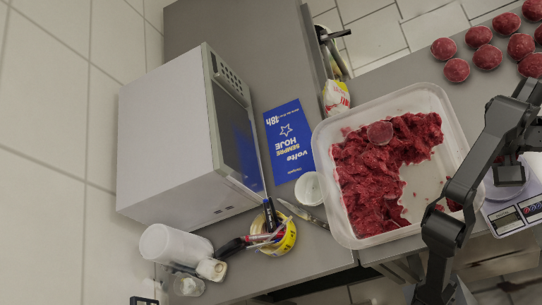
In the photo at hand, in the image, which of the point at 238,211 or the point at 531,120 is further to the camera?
the point at 238,211

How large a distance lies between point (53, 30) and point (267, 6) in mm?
774

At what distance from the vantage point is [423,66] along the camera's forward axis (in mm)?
1423

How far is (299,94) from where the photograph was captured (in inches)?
61.56

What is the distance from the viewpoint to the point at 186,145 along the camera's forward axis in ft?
4.28

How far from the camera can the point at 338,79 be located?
8.201ft

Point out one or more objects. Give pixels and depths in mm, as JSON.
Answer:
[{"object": "meatball", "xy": [477, 35], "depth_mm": 1335}, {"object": "microwave oven", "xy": [162, 163], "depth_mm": 1317}]

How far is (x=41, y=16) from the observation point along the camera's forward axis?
1.41 metres

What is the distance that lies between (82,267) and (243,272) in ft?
1.45

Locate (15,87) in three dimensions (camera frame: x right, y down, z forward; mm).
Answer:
(-662, -167, 1216)

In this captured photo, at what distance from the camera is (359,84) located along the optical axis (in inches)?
59.10

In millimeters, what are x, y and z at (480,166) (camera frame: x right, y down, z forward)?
(377, 26, 844)

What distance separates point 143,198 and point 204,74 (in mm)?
402

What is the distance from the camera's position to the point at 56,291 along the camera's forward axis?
3.662 feet

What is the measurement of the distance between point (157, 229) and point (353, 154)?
1.964 ft

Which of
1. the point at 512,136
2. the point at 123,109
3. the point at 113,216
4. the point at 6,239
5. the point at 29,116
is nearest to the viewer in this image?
the point at 512,136

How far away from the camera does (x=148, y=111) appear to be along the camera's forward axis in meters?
1.44

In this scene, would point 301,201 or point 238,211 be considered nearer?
point 301,201
